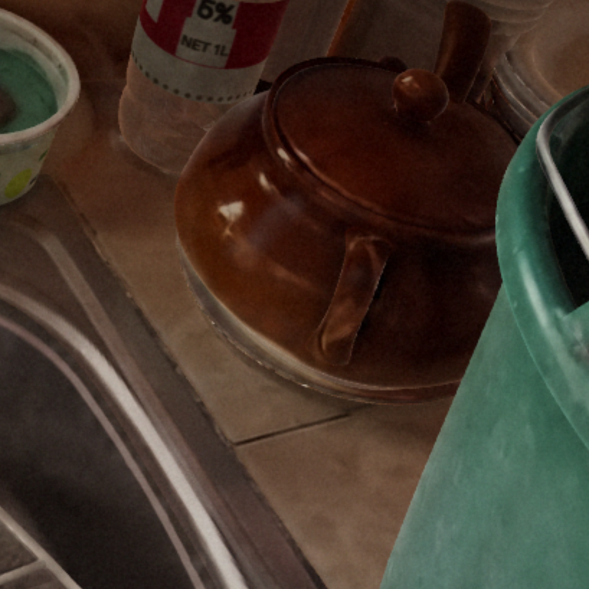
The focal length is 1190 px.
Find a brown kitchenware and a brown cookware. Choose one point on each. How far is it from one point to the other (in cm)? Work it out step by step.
Brown kitchenware: pixel (460, 43), depth ≈ 67.9 cm
Brown cookware: pixel (359, 137), depth ≈ 59.3 cm
Gap across the image ≈ 9.1 cm
Depth gap = 67.9 − 59.3 = 8.6 cm
Distance = √(gap across the image² + depth gap²) = √(9.1² + 8.6²) = 12.5 cm
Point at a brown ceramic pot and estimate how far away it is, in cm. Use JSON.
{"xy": [343, 261], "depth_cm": 57.2}
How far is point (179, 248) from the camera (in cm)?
65.7
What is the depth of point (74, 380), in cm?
61.5
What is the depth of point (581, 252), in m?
0.40
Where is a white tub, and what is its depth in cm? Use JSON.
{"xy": [3, 35], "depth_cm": 70.0}
